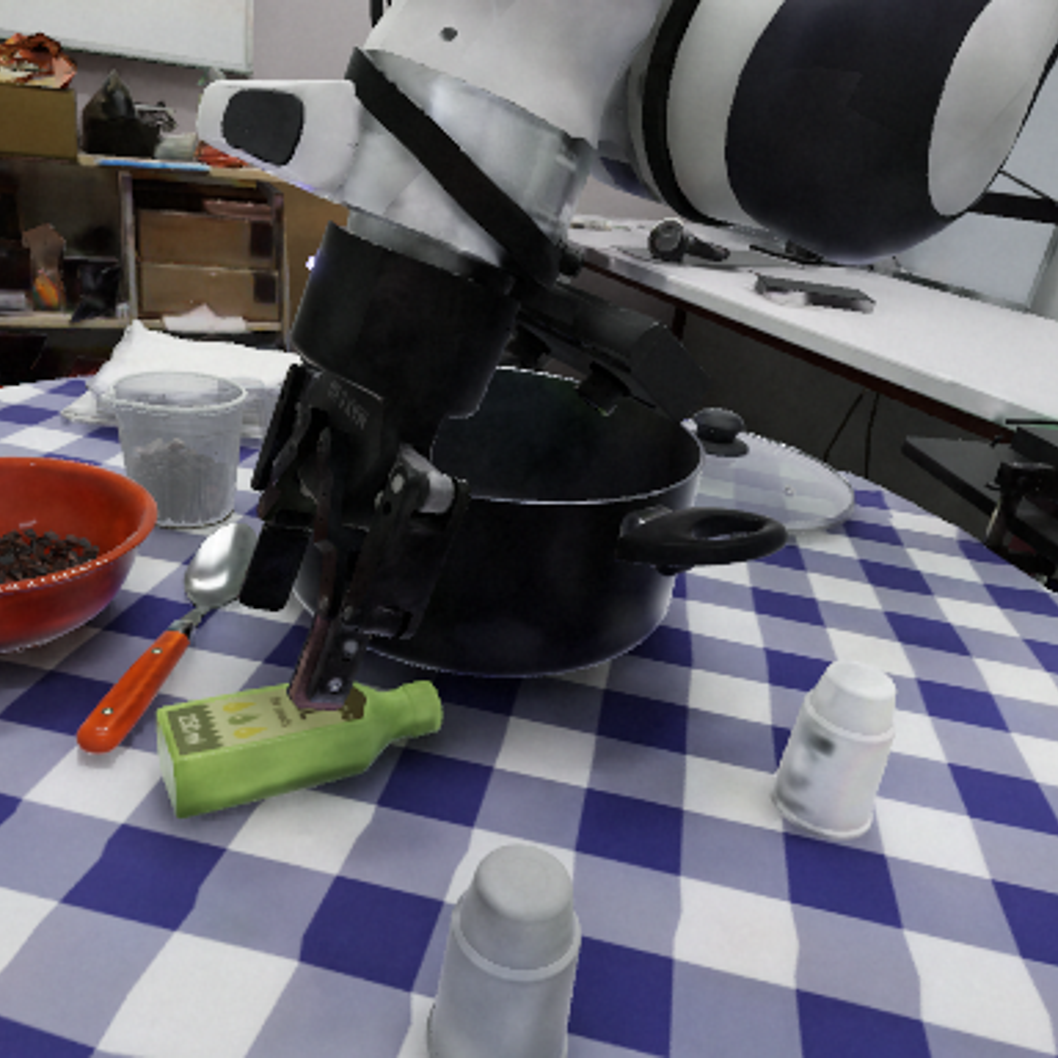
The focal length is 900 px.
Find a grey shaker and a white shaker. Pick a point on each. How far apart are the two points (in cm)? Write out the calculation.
Grey shaker: at (494, 993), depth ≈ 25.5 cm
White shaker: at (819, 770), depth ≈ 38.7 cm
Gap in the image plane ≈ 14.2 cm
Depth gap = 38.7 - 25.5 = 13.2 cm
Total distance = sqrt(gap in the image plane^2 + depth gap^2) = sqrt(14.2^2 + 13.2^2) = 19.4 cm
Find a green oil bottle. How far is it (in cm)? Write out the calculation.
Location: (219, 772)
Edge pixels: (160, 765), (440, 699)
Size in pixels = sqrt((440 - 160)^2 + (765 - 699)^2) = 288 px
Actual size ≈ 12.2 cm
Depth = focal length * actual size / size in pixels = 900 * 12.2 / 288 = 38.1 cm
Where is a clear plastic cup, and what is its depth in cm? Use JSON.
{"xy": [180, 458], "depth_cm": 56.2}
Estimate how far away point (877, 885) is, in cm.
37.3
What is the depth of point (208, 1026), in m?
0.283
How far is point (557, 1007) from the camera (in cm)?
26.3
